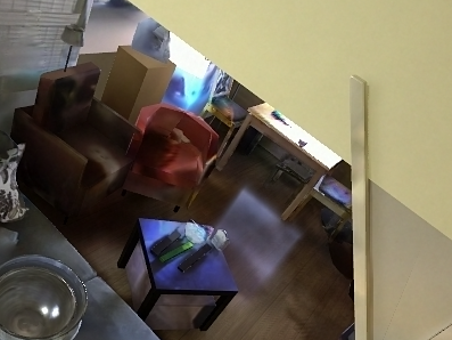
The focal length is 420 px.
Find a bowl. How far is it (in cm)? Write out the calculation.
Pixel: (26, 297)
Opposite edges: (32, 267), (32, 338)
Span in pixels = 338 − 267 = 71 px
Physical span ≈ 18.8 cm
Distance = focal length × physical span ÷ span in pixels = 420 × 18.8 ÷ 71 = 111.2 cm
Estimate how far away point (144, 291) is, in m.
2.665
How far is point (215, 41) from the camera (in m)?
0.546
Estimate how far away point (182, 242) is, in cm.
272.7
